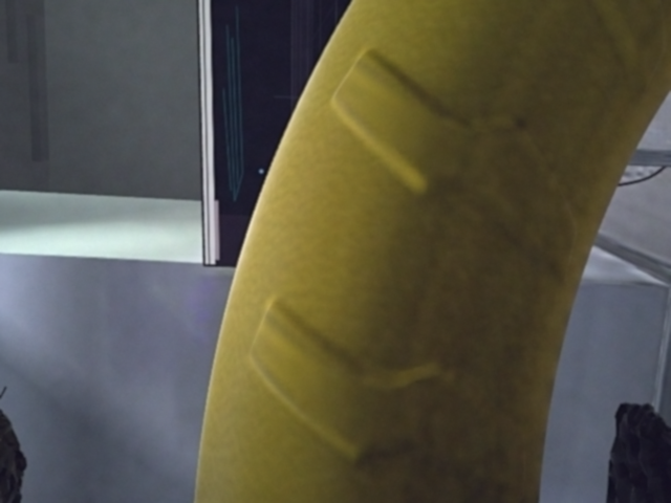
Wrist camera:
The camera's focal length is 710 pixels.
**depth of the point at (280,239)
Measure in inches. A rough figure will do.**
Depth: 3 inches.

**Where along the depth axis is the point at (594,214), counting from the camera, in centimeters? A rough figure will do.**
Its depth is about 8 centimeters.

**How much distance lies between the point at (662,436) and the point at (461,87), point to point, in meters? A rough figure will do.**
Approximately 0.05 meters.

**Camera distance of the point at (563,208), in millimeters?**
Maybe 73 millimeters.

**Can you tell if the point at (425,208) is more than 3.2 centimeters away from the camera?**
yes

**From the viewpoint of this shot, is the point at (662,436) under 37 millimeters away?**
no

